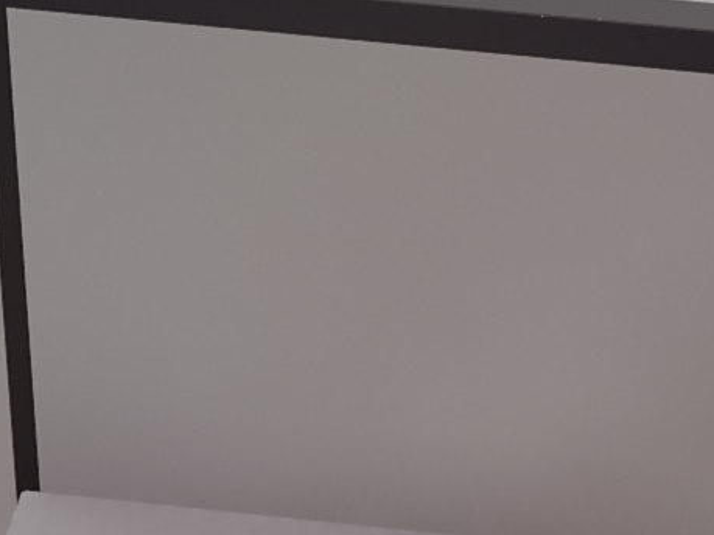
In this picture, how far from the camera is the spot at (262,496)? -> Approximately 9.3 ft.
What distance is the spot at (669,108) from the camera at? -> I'd estimate 8.6 ft.
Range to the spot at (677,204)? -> Looks like 8.7 ft.
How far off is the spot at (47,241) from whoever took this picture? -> Approximately 9.0 ft.
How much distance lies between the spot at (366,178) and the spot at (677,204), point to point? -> Just about 0.5 ft.
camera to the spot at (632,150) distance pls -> That's 8.7 ft.
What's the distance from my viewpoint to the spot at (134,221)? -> I'd estimate 9.0 ft.
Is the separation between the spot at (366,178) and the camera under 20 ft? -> yes
